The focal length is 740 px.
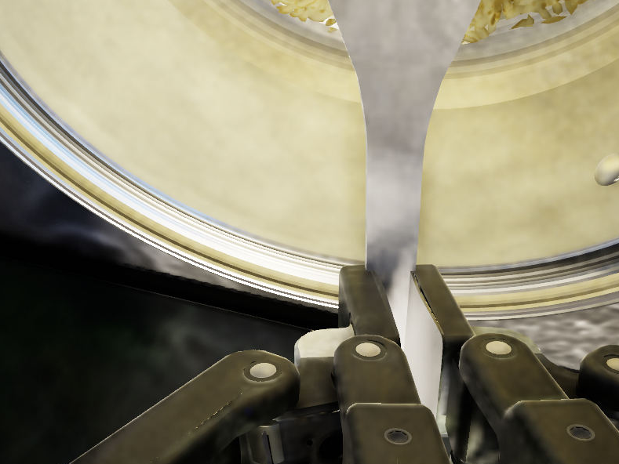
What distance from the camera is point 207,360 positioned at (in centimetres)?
40.1

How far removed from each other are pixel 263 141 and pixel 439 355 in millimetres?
102

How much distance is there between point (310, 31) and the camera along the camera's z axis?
0.238 m

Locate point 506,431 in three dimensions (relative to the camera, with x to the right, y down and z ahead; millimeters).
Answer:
(28, 28, 108)

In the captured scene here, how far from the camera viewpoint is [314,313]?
1.391ft

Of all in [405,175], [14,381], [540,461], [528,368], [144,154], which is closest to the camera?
[540,461]

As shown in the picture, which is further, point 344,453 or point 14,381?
point 14,381

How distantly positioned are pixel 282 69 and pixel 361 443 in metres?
0.159

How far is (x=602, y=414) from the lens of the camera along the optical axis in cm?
10.2

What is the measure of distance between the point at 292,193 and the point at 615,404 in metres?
0.114

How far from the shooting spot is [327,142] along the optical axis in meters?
0.224

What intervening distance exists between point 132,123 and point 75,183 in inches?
0.94

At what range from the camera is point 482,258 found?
0.628 ft

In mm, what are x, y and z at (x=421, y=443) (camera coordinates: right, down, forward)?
(14, 27, 95)

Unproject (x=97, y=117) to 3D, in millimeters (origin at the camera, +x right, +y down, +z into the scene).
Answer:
(-55, -29, 189)

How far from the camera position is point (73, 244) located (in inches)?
17.03

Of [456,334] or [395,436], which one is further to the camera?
[456,334]

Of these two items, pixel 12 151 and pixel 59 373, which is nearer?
pixel 12 151

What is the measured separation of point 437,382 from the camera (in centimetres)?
14.0

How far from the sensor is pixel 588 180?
0.184 meters

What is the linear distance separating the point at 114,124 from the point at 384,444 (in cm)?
12.8

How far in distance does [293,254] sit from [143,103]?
0.191 feet

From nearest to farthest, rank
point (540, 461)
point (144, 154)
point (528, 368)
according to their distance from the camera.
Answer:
point (540, 461) → point (528, 368) → point (144, 154)
